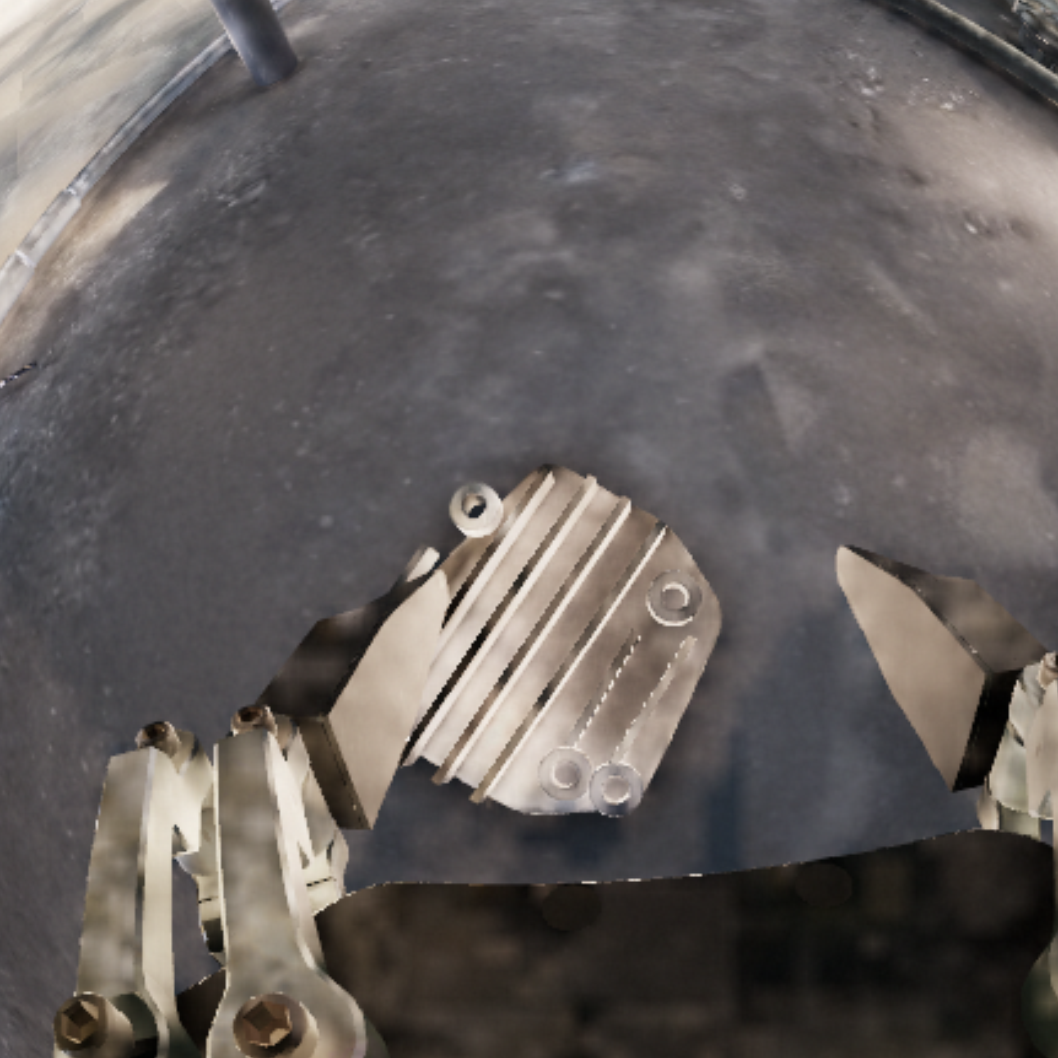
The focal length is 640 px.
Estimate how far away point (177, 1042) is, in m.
0.03
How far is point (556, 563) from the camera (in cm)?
16.2
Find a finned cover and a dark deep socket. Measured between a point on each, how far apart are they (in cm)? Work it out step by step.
Finned cover: pixel (602, 651), depth ≈ 15.6 cm
Dark deep socket: pixel (254, 25), depth ≈ 21.0 cm
Gap in the image plane ≈ 33.2 cm
Depth gap = 21.0 − 15.6 = 5.4 cm
Total distance = √(gap in the image plane² + depth gap²) = √(33.2² + 5.4²) = 33.6 cm
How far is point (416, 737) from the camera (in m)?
0.14
